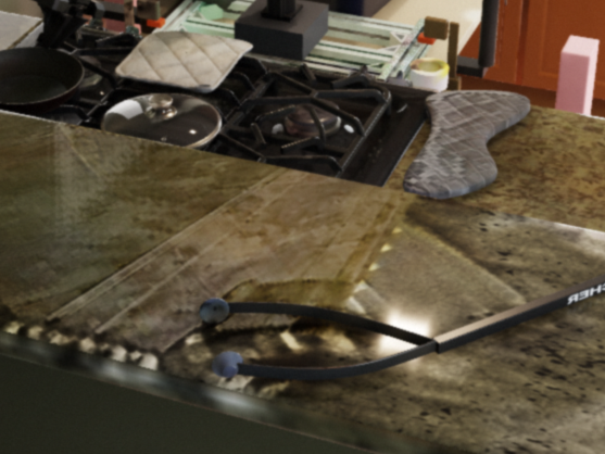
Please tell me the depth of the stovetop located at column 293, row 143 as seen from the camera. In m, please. 2.48
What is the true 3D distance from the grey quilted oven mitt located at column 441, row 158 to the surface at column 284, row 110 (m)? 0.27
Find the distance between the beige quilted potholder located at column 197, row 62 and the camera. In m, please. 2.68
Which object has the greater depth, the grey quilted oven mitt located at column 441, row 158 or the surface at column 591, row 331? grey quilted oven mitt located at column 441, row 158
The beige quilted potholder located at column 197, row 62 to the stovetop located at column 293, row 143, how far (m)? 0.30
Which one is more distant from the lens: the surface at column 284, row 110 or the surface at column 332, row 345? surface at column 284, row 110
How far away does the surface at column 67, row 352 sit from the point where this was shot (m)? 1.87
